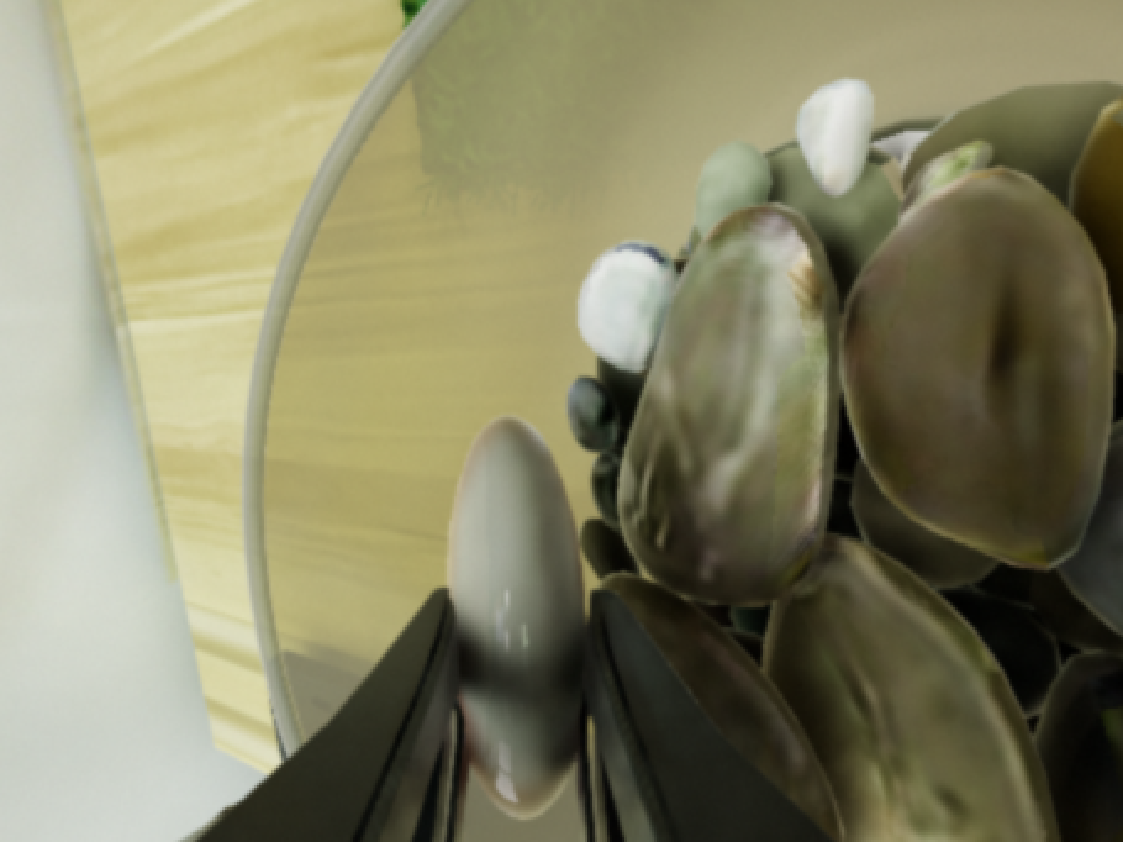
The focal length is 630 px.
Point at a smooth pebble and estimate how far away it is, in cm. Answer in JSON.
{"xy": [541, 662], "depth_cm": 7.5}
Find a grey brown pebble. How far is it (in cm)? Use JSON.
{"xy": [758, 287], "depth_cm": 9.8}
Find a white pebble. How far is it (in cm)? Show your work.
Pixel: (830, 144)
Endpoints: (835, 81), (835, 194)
Size in pixels = 194 - 81 = 113 px
True size: about 1.8 cm
Depth = focal length * true size / size in pixels = 630 * 1.8 / 113 = 10.0 cm
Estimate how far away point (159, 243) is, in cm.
36.0
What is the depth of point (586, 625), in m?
0.086
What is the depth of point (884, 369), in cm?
8.6
